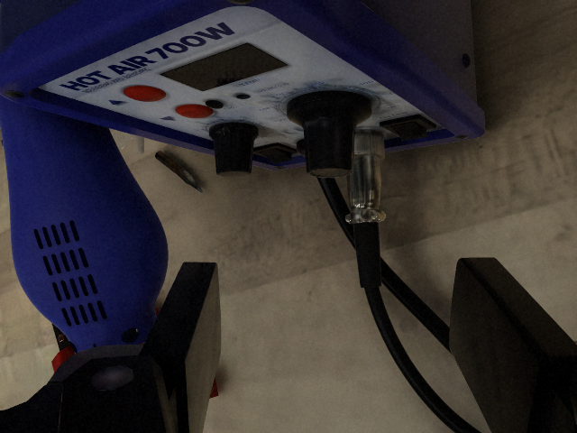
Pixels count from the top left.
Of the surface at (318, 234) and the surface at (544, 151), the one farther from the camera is the surface at (318, 234).
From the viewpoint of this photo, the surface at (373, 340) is 22.2 cm away.
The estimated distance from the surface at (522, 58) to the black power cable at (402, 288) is 9.6 cm.
